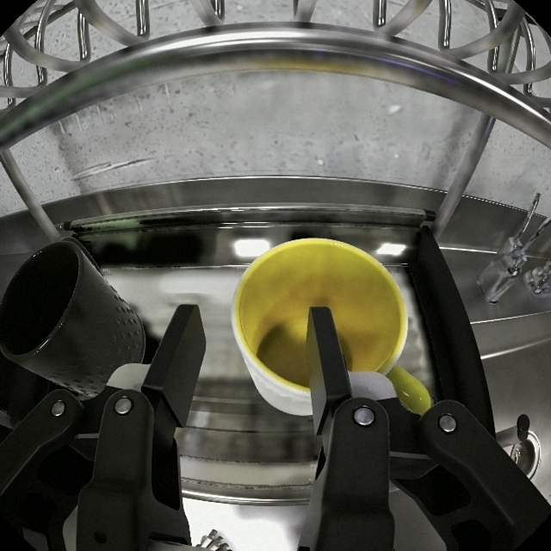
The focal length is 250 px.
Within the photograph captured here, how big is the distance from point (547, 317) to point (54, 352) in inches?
26.20

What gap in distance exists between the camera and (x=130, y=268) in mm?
252

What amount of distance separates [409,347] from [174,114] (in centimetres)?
32.0

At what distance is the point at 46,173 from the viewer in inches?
9.24

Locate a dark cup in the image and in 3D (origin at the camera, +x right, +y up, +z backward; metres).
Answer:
(46, 309), at (-0.206, -0.030, -0.157)

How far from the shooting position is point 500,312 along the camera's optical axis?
0.861ft

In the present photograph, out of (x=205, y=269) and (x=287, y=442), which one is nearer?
(x=287, y=442)

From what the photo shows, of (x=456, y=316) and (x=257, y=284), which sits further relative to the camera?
(x=456, y=316)

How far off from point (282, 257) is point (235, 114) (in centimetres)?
17.3

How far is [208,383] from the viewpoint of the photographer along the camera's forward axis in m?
0.18

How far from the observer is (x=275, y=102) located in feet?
0.66

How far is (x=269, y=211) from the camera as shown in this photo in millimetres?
226

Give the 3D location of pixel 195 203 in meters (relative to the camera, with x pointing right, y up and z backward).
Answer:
(-0.100, 0.090, -0.295)

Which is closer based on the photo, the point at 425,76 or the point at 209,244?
the point at 425,76

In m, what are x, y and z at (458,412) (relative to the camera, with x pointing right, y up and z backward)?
(0.040, -0.030, -0.039)

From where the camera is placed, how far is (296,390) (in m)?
0.09

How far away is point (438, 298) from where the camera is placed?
0.683ft

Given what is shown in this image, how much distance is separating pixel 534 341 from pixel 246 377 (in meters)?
0.70
